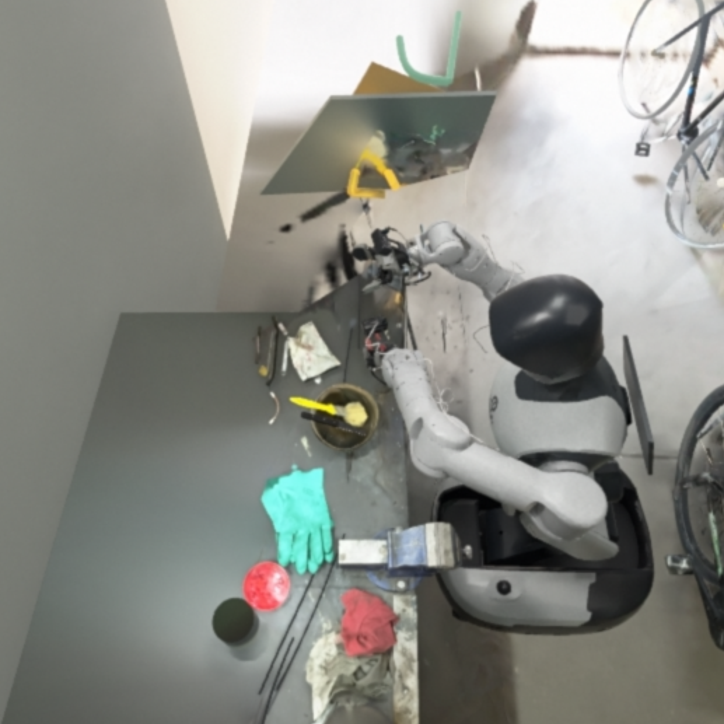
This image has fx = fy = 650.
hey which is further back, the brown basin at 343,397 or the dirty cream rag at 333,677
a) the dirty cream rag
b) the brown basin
b
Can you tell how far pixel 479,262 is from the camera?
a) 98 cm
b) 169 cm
b
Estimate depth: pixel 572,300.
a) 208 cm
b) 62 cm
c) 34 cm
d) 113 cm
d
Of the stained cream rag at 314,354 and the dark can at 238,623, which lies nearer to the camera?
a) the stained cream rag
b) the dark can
b
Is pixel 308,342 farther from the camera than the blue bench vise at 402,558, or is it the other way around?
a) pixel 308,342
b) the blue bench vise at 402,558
a
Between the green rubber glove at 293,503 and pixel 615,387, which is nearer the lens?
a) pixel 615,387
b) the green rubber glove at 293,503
a
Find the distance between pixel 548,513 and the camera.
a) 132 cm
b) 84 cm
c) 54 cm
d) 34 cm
a
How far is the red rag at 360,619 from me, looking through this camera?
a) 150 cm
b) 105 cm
a
